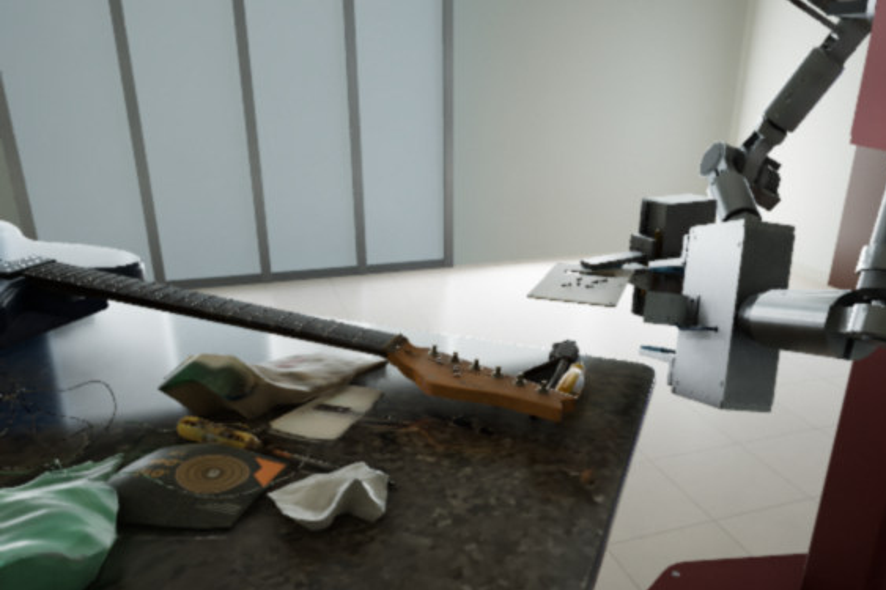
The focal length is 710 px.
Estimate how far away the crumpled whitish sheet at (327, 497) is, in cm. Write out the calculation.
Real size: about 8.4 cm
Endpoints: (277, 505), (386, 489)
Apparent size = sqrt((386 - 277)^2 + (505 - 489)^2) = 110 px
Distance from the camera = focal length * real size / apparent size = 710 * 8.4 / 110 = 54.2 cm
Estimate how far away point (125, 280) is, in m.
0.823
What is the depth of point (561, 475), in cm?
62.4
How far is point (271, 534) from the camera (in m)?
0.537
